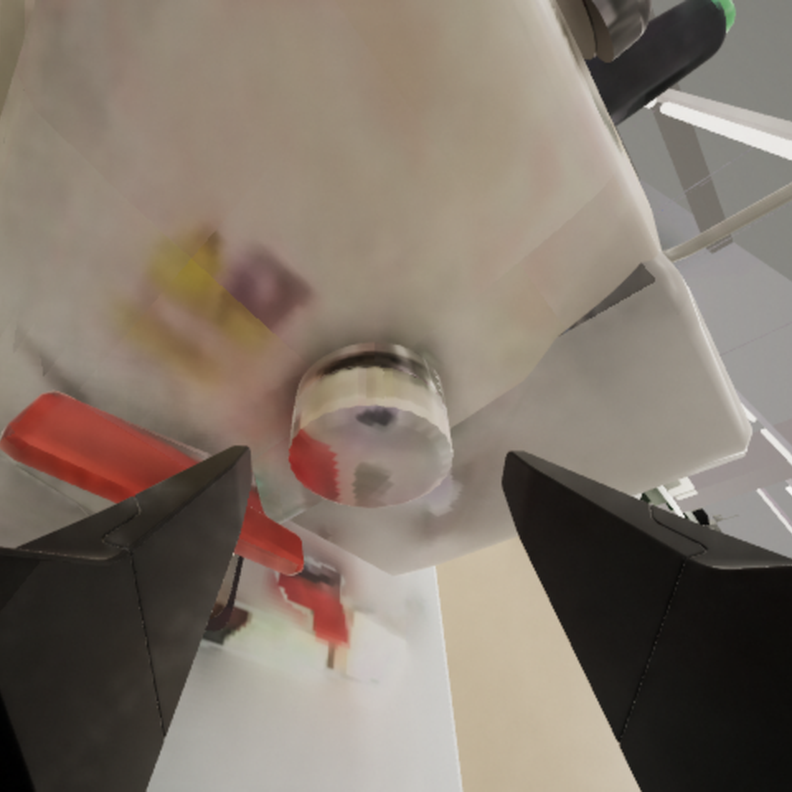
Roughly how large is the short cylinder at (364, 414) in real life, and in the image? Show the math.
Real span ≈ 4.9 cm
Edges: (355, 344), (378, 507)
Span in pixels = √((378 - 355)² + (507 - 344)²) = 165 px
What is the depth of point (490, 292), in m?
0.113
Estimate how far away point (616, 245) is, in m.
0.110
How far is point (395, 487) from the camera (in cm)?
12.3
